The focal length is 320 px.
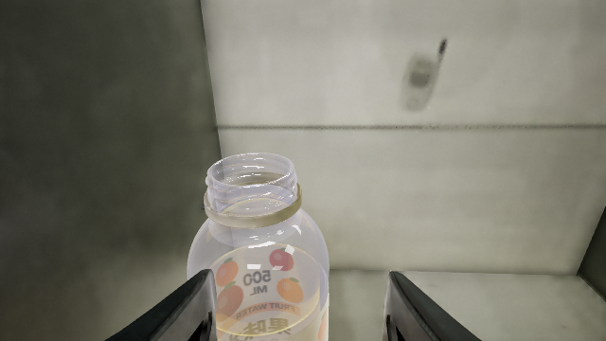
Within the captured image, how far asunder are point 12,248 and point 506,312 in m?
0.35

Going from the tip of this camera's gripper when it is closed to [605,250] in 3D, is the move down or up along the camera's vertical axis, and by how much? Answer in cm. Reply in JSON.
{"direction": "down", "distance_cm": 4.0}

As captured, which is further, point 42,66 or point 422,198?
point 422,198

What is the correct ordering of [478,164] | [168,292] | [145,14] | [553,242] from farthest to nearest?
1. [553,242]
2. [478,164]
3. [168,292]
4. [145,14]

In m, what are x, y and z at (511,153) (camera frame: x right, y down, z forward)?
(0.188, -0.015, 0.286)

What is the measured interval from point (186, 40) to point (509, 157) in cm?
28.8

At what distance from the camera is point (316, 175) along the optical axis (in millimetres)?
305

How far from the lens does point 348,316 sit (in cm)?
29.1

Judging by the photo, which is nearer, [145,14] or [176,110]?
[145,14]

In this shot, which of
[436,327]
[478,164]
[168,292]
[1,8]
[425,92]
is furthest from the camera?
[478,164]

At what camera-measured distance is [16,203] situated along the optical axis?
100 millimetres

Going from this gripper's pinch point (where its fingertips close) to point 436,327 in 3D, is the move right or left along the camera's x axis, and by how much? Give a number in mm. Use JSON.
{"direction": "right", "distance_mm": 30}

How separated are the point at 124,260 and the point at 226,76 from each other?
171 mm

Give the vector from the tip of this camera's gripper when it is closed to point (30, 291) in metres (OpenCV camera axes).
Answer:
(-0.089, 0.004, 0.008)

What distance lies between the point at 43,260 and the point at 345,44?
0.23 meters

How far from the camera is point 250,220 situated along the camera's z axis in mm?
110

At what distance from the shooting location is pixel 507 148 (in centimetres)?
28.4

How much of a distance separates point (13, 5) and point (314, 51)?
194 mm

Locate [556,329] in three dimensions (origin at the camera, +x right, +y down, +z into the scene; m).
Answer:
(0.220, 0.138, 0.276)

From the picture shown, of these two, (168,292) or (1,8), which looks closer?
(1,8)

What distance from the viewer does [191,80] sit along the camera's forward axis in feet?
0.77

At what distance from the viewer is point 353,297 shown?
0.31 m

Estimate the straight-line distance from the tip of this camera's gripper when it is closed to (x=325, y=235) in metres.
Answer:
0.24

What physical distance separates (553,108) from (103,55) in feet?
1.07

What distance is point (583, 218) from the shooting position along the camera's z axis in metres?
0.31

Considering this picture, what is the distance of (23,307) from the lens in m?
0.10

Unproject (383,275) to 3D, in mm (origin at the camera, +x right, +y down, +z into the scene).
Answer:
(85, 112, 339)
